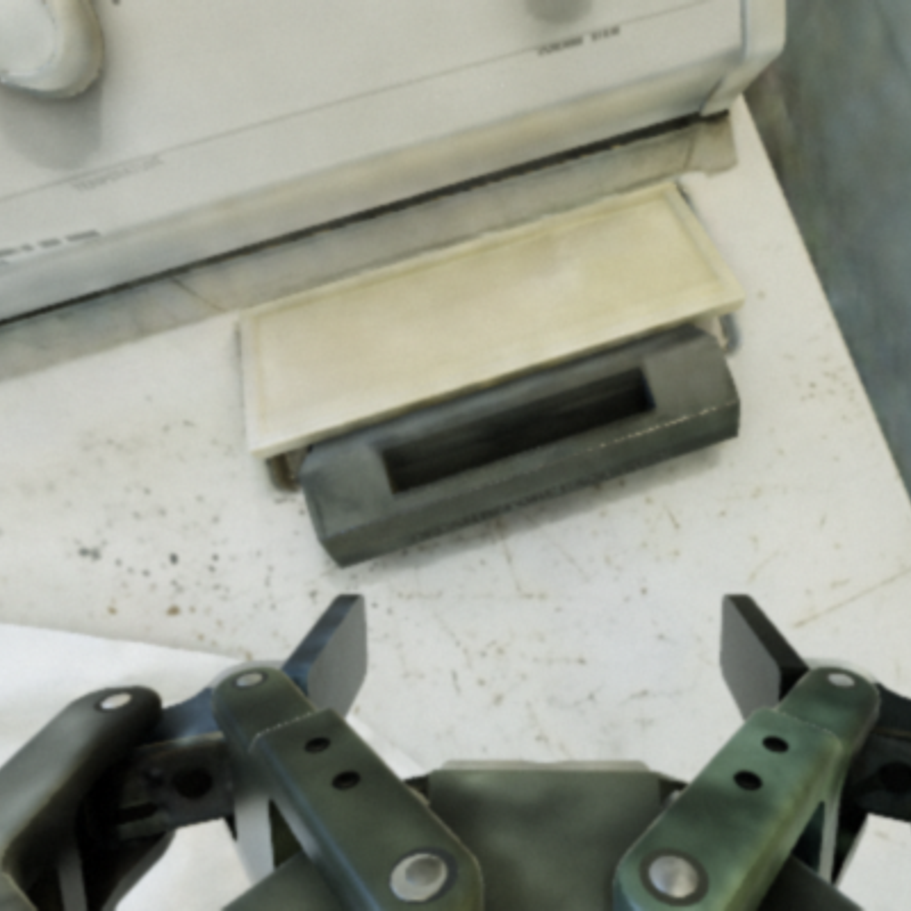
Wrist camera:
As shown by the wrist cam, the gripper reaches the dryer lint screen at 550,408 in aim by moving up.
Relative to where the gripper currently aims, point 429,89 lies 44 mm left and 163 mm up.
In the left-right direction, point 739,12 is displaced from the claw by 78 mm right.
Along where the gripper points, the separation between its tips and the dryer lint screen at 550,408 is 102 mm.
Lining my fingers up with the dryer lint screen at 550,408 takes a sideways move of 3 mm right.
